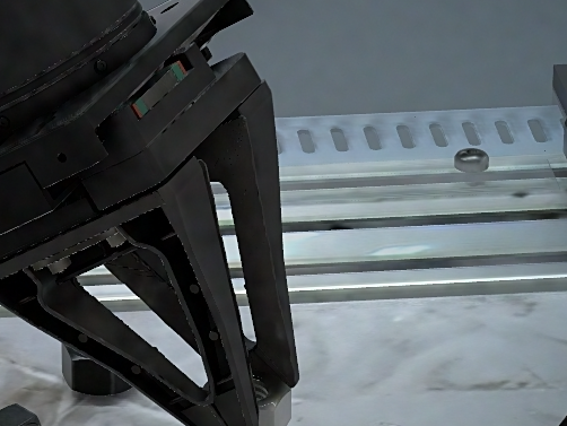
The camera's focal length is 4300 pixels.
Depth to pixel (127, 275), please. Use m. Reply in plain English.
Roughly 1.141 m from the viewpoint.
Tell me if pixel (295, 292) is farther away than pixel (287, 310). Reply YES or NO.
YES
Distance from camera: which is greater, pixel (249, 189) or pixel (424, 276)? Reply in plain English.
Pixel (424, 276) lies farther out.
